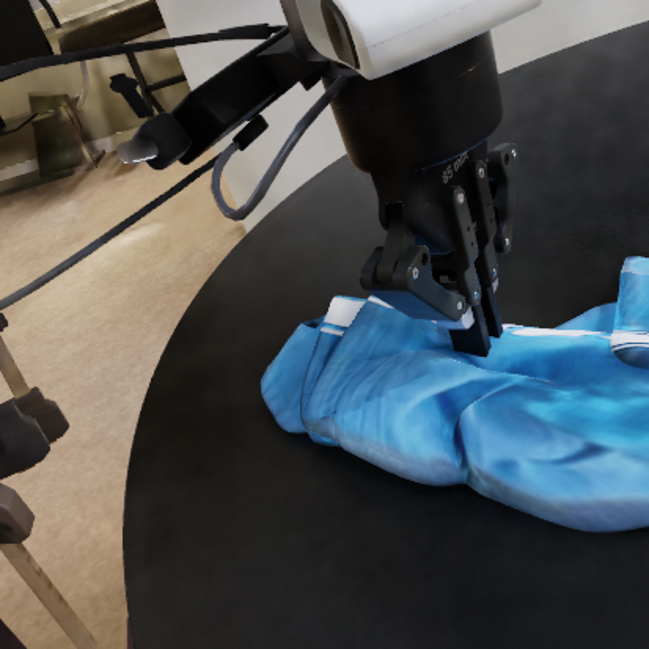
Estimate the distance between the camera and the blue kitchen towel at pixel column 572, row 399. Reply in plain English.
345 millimetres, roughly.
Along the camera's optical axis, how much farther is pixel column 574, row 126 than pixel column 608, row 429? Reply in plain English.
About 358 millimetres further away.
When you look at this photo, can you tell me which of the two, pixel column 332, row 231 or pixel column 297, row 161, is positioned farther away from the camera that took it? Reply in plain English.
I'd go with pixel column 297, row 161.
